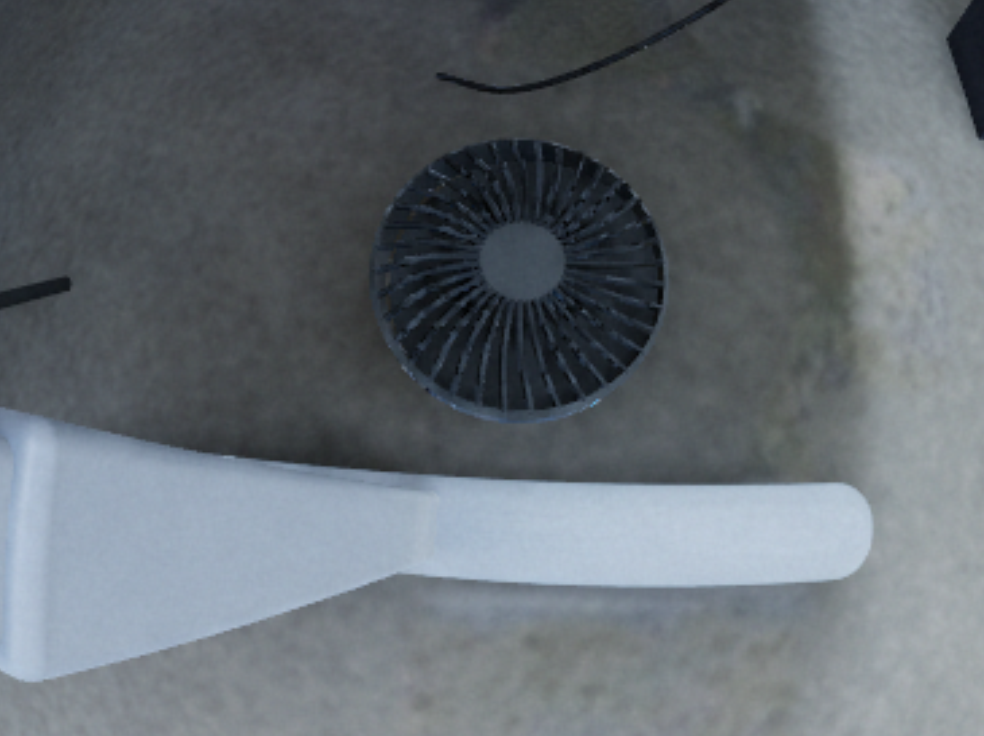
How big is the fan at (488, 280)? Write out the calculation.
Actual size ≈ 20.6 cm
Endpoints: (369, 280), (668, 280)
Size in pixels = 668 - 369 = 299 px
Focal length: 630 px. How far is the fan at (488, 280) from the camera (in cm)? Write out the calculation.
Distance = focal length × actual size / size in pixels = 630 × 20.6 / 299 = 43.4 cm
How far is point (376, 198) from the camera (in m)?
0.532
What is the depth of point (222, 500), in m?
0.145
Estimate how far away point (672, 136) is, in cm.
53.1
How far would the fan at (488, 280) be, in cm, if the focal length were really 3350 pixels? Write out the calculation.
Distance = focal length × actual size / size in pixels = 3350 × 20.6 / 299 = 230.8 cm
